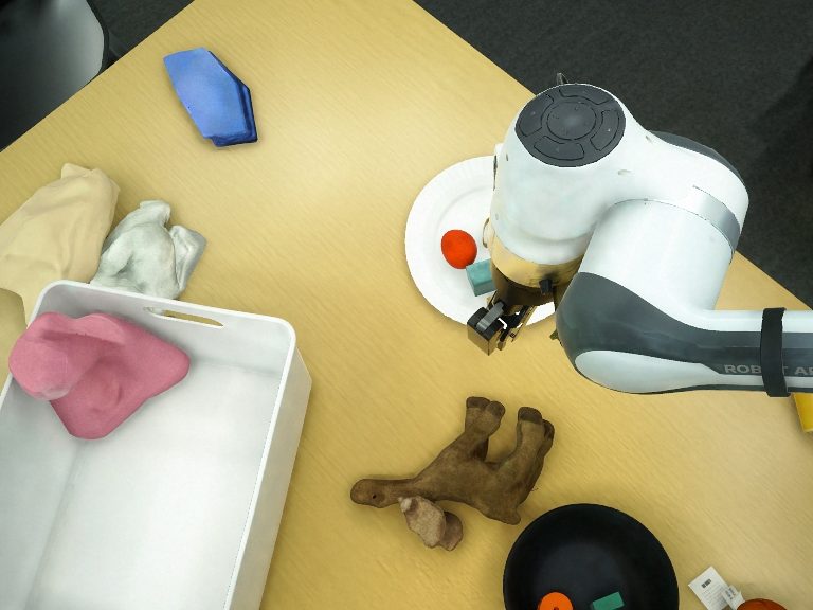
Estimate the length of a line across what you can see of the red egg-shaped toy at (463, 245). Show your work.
Physical size ≈ 4.2 cm
Edge pixels: (443, 256), (475, 240)
Size in the image = √((475 - 443)² + (256 - 240)²) = 36 px
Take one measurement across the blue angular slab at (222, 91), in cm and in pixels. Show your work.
Physical size ≈ 8.3 cm
Edge pixels: (188, 112), (241, 80)
Size in the image = √((241 - 188)² + (112 - 80)²) = 62 px
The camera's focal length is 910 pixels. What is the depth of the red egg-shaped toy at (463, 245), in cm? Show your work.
Depth = focal length × physical size / size in the image = 910 × 4.2 / 36 = 106.2 cm
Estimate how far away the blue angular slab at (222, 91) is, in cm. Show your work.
Depth = focal length × physical size / size in the image = 910 × 8.3 / 62 = 121.8 cm
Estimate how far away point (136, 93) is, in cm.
123.1
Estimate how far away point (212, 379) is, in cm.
106.8
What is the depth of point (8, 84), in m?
1.441
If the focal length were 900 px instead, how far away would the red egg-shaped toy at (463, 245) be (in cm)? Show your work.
Depth = focal length × physical size / size in the image = 900 × 4.2 / 36 = 105.0 cm
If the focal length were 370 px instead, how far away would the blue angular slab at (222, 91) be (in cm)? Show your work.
Depth = focal length × physical size / size in the image = 370 × 8.3 / 62 = 49.5 cm
